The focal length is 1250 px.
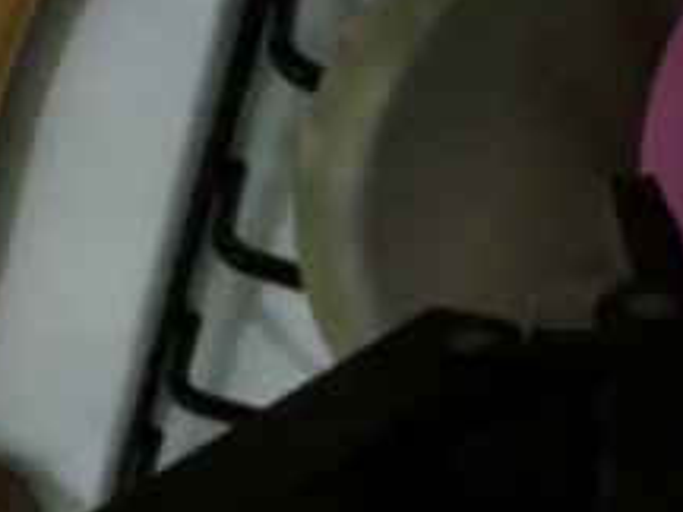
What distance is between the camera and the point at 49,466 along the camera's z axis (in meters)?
0.42

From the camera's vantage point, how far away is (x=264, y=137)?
32.4 cm

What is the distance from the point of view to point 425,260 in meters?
0.19

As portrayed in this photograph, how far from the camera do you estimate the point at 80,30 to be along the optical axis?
0.29 metres

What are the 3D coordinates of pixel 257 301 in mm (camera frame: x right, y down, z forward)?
(-25, 13, 382)

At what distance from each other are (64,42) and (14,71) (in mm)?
17

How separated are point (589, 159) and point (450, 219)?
4.3 cm

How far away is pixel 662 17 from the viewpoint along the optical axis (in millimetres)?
228

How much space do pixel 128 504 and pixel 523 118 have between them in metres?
0.14

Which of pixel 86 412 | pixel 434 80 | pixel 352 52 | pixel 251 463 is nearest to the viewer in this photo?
pixel 251 463

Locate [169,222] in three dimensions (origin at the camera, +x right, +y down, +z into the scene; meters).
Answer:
(-0.044, -0.009, 0.330)

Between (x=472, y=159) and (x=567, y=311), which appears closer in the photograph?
(x=567, y=311)

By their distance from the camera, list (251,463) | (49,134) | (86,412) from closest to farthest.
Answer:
(251,463) → (49,134) → (86,412)

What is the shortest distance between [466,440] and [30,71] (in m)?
0.21

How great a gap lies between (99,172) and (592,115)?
140 mm

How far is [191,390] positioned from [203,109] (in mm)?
79

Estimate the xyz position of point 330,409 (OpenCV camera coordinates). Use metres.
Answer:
(-0.001, 0.013, 0.110)

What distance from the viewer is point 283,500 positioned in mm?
99

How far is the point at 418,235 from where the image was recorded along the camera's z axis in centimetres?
19.0

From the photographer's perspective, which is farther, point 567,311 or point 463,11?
point 463,11

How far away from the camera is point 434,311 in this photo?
4.92 inches

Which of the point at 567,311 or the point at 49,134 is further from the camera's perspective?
the point at 49,134

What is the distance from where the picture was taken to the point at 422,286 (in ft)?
0.63
